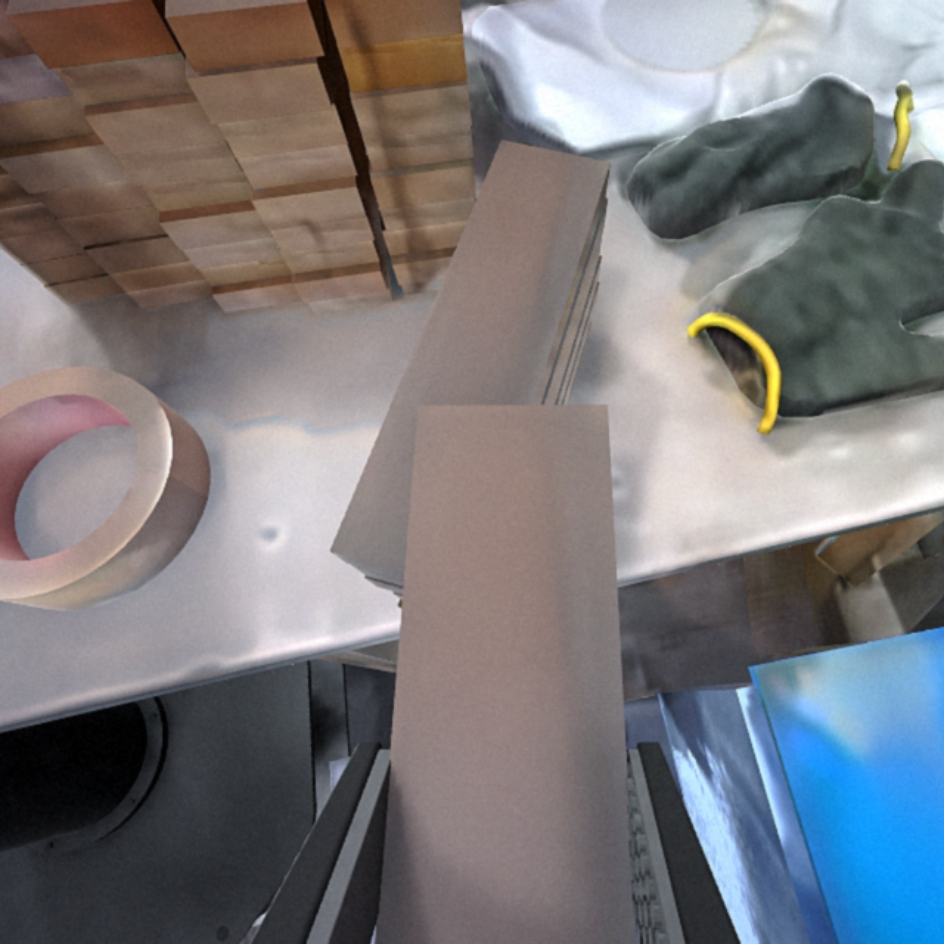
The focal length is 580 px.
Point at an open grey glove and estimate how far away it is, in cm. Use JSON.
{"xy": [809, 320], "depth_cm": 31.1}
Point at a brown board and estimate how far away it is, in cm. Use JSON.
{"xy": [5, 186], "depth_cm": 26.1}
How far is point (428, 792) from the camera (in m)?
0.109
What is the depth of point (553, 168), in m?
0.229
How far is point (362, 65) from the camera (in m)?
0.216
